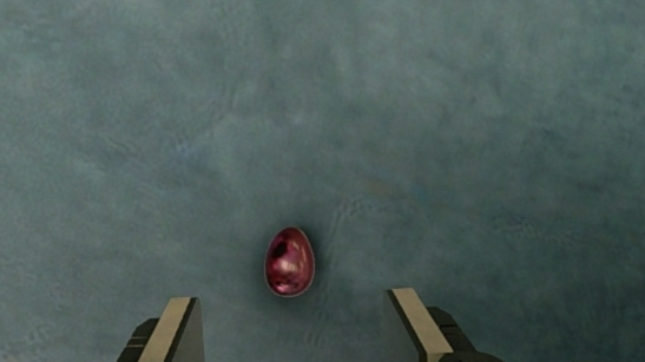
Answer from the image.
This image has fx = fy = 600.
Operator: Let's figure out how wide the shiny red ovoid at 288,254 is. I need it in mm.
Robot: 17
